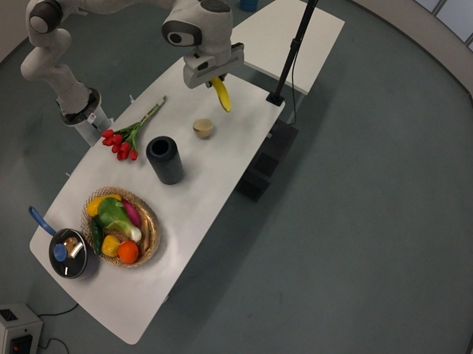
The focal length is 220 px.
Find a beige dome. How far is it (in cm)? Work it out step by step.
Position in the image: (199, 128)
Edges: (192, 128), (212, 128)
Apparent span = 212 − 192 = 20 px
Real span ≈ 7.6 cm
Distance from the camera = focal length × real span ÷ apparent span = 220 × 7.6 ÷ 20 = 83.6 cm
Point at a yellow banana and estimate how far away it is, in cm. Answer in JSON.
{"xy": [218, 84], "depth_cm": 66.1}
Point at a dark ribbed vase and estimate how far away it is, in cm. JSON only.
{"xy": [166, 164], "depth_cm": 63.3}
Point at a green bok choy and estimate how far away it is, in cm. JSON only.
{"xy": [114, 216], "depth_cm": 64.4}
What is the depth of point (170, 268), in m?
0.682
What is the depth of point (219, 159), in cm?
84.5
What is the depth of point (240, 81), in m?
1.009
